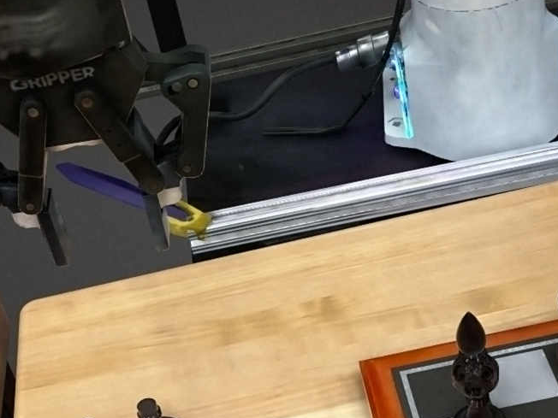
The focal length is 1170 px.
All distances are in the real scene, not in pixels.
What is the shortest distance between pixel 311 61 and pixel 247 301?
36.4 centimetres

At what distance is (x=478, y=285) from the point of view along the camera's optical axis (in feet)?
2.579

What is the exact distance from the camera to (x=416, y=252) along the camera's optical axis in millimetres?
825

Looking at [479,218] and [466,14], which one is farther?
[466,14]

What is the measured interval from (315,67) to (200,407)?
464mm

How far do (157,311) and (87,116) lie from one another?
1.009 feet

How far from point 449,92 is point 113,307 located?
36.0 cm

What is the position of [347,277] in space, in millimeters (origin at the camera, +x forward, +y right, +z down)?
(816, 48, 48)

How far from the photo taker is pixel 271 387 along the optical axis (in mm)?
742

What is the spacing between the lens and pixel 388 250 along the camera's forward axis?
832 millimetres

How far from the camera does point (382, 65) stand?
109.3cm

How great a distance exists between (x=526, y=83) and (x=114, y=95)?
1.795 feet

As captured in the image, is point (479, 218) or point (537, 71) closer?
point (479, 218)

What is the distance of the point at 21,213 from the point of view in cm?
58.0

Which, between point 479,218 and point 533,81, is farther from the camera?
point 533,81

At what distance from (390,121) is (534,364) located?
44.0 centimetres

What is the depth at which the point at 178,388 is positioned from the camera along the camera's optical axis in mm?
756

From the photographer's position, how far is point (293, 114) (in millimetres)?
1176

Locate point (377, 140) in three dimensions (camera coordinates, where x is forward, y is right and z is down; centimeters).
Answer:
(111.5, 9.3, -6.4)

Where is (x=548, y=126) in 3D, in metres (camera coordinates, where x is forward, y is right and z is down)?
(1.033, 0.234, -0.071)

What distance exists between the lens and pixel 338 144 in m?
1.121
